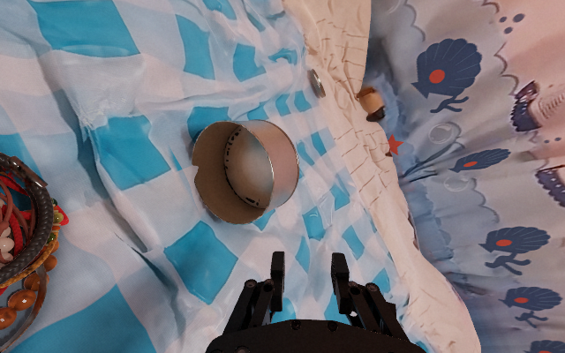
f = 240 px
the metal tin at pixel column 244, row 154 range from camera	0.277 m
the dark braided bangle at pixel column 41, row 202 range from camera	0.136 m
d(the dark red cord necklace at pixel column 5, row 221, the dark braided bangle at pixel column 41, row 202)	0.016 m
